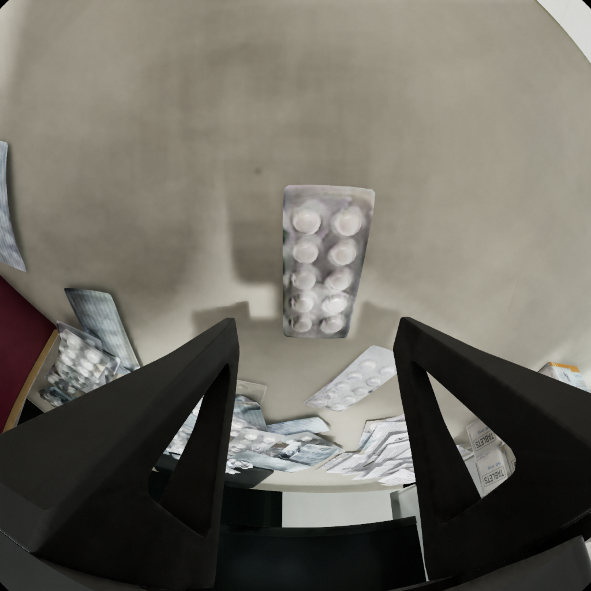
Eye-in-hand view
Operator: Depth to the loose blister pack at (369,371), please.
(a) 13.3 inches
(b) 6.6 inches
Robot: (b) 6.6 inches
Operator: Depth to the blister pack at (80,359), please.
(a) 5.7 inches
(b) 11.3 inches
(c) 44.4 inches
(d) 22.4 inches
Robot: (a) 5.7 inches
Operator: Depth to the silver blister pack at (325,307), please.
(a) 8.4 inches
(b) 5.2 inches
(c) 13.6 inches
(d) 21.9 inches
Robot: (b) 5.2 inches
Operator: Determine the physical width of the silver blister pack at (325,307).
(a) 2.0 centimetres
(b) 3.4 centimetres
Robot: (b) 3.4 centimetres
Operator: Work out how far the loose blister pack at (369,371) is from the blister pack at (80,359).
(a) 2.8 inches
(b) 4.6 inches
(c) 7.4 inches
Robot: (c) 7.4 inches
